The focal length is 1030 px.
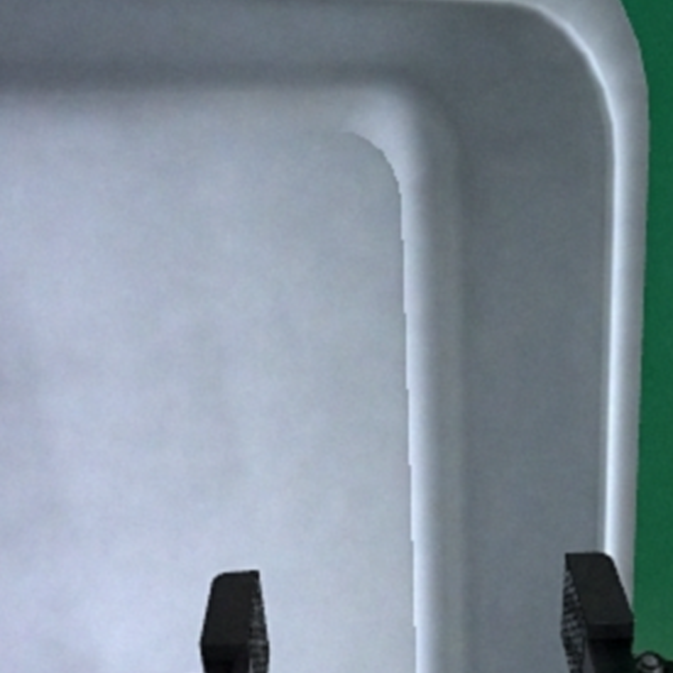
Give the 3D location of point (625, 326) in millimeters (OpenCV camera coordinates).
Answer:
(65, -2, 230)

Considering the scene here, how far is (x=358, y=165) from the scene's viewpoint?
0.780ft

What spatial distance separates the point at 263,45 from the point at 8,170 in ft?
0.169

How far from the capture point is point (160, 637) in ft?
0.728

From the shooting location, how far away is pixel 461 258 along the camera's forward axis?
250 mm

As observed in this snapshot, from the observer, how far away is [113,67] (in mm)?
194

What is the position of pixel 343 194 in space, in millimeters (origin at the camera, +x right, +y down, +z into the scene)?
(2, -31, 236)

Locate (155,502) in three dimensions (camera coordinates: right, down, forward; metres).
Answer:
(-0.038, 0.035, 0.218)

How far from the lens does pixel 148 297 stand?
212 mm

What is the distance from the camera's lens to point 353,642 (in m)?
0.255

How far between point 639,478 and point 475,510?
3.31 inches

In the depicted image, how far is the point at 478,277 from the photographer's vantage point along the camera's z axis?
24.8 cm

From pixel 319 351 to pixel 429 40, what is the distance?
0.071 metres

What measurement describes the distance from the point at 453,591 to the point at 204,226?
0.387 ft

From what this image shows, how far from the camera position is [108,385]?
20.9 cm

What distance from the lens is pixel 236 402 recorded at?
22.6 centimetres
